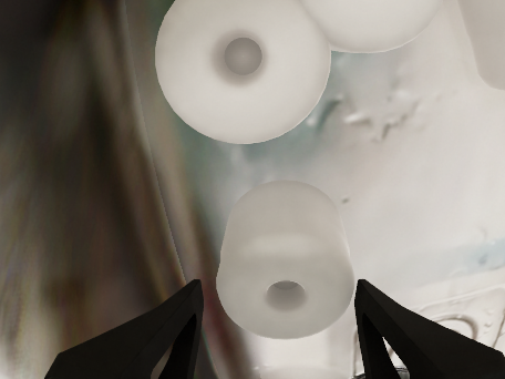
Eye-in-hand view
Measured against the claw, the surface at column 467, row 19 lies right.
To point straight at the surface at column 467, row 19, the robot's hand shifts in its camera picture up.
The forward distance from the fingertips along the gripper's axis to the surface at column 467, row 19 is 2.4 cm.
